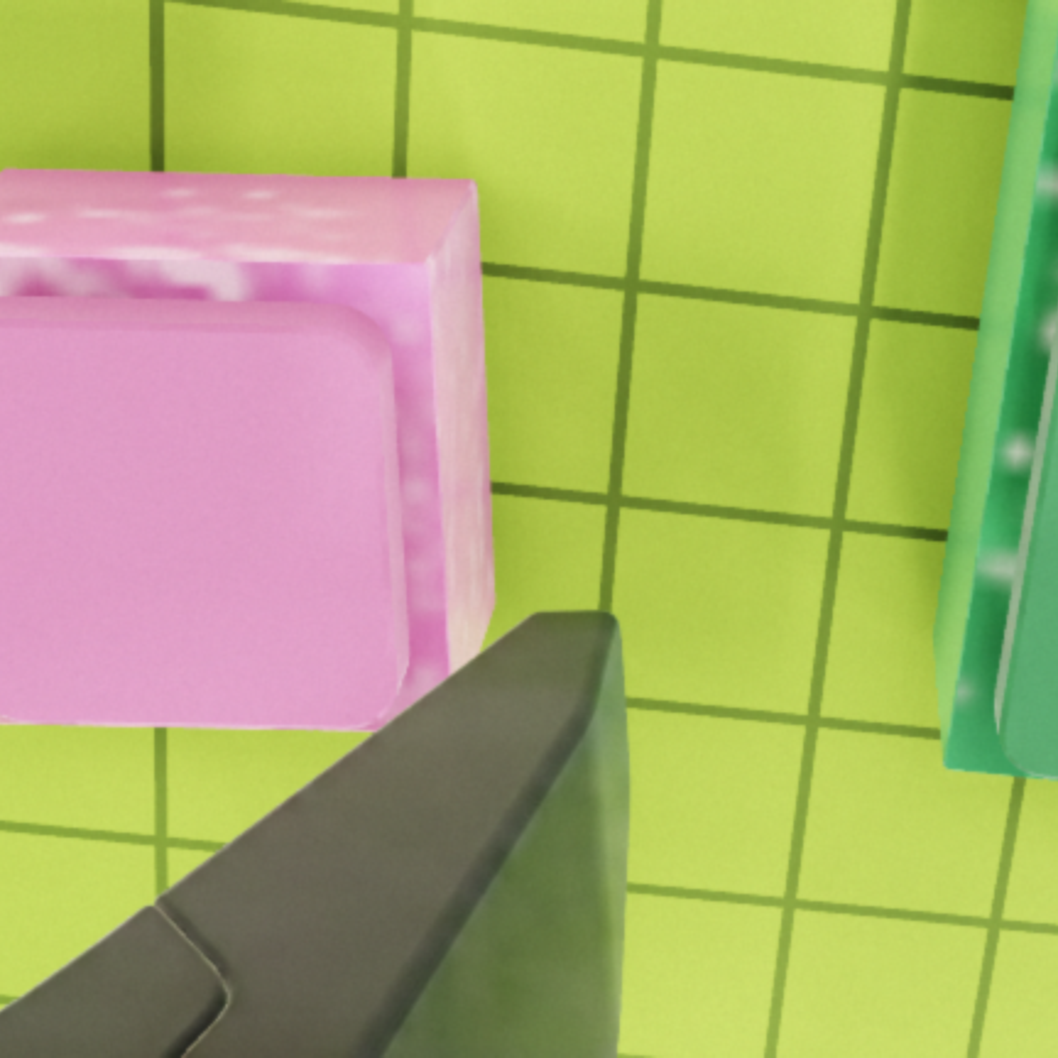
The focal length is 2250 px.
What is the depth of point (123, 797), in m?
0.17
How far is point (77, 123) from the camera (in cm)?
14.9
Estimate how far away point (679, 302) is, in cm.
15.4
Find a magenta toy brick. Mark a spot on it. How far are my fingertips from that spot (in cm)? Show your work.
Where the fingertips would meet: pixel (995, 703), depth ~ 11.0 cm
Magenta toy brick: pixel (101, 366), depth ~ 13.1 cm
Forward = object depth - fingertip depth = 13.1 - 11.0 = 2.1 cm
Right of the fingertips ~ -5.1 cm
Down from the fingertips ~ -1.8 cm
Straight-line distance = sqrt(forward**2 + right**2 + down**2) = sqrt(2.1**2 + (-5.1)**2 + (-1.8)**2) = 5.8 cm
